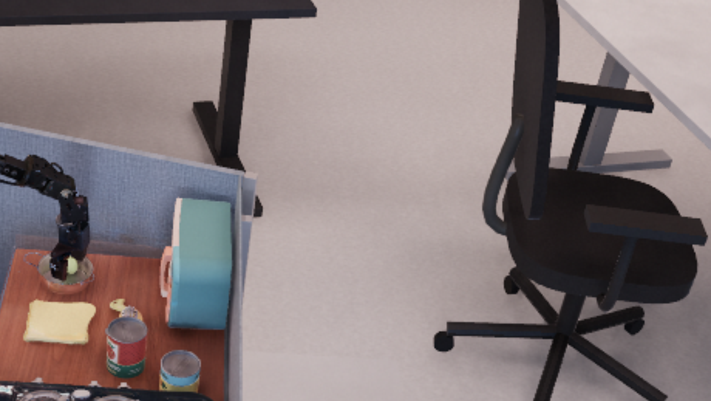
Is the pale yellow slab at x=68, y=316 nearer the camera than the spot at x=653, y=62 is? yep
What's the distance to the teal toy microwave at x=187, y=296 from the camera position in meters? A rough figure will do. ~2.0 metres
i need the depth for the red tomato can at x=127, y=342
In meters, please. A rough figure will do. ~1.9 metres
